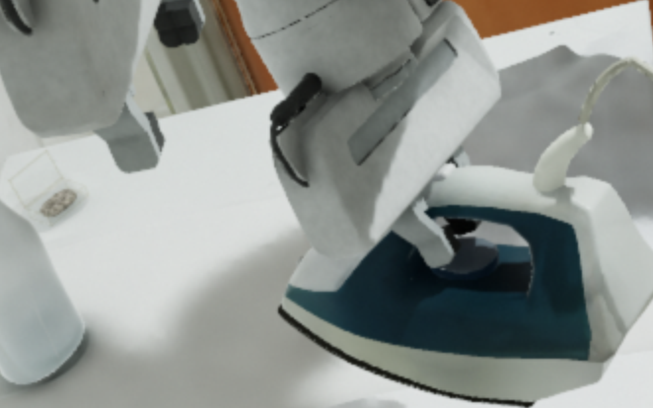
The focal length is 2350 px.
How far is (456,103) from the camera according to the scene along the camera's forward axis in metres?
1.38

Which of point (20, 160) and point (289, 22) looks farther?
point (20, 160)

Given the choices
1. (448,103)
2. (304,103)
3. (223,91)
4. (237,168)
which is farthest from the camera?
(223,91)

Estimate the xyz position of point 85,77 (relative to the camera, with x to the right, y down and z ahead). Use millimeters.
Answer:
(-87, -46, 853)

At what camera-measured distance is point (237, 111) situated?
6.242 ft

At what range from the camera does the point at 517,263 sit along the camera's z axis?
136.6 centimetres

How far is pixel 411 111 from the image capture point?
133.8cm

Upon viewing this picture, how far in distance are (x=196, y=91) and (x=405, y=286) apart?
1578mm

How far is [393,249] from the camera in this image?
135.9 cm

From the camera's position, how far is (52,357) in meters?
1.68

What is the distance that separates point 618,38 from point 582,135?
541 mm

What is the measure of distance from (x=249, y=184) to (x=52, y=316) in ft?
0.71

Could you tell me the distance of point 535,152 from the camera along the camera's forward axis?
1.67m

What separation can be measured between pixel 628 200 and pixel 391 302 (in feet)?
0.98

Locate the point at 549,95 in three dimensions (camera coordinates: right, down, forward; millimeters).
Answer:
(163, -80, 1722)

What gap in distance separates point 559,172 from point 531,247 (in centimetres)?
4.6

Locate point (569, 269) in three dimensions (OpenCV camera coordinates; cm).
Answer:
(13.5, 3.6, 130.8)

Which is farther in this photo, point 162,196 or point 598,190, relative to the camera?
point 162,196

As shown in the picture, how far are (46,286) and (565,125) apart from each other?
0.39m

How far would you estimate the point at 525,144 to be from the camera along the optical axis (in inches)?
65.99

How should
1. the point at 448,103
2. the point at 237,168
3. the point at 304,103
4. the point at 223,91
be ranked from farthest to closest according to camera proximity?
the point at 223,91 > the point at 237,168 > the point at 448,103 > the point at 304,103

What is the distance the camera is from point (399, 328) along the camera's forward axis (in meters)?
1.36

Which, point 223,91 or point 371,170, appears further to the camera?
point 223,91
